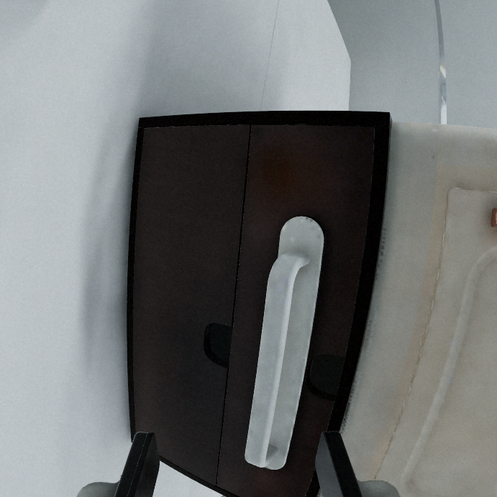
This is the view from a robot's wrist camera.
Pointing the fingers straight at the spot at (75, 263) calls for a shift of 12.8 centimeters left and 2.3 centimeters up.
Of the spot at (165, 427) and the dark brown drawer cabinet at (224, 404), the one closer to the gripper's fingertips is the dark brown drawer cabinet at (224, 404).
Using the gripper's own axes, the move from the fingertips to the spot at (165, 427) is 6.9 centimeters left, 15.0 centimeters down and 14.9 centimeters forward.
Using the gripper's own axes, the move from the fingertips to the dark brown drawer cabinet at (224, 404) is 1.0 centimeters left, 9.2 centimeters down and 12.4 centimeters forward.
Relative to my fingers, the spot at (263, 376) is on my right.
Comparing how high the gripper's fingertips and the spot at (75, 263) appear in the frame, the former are lower.
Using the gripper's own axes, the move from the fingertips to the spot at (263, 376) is 1.6 centimeters right, 2.6 centimeters down and 7.7 centimeters forward.
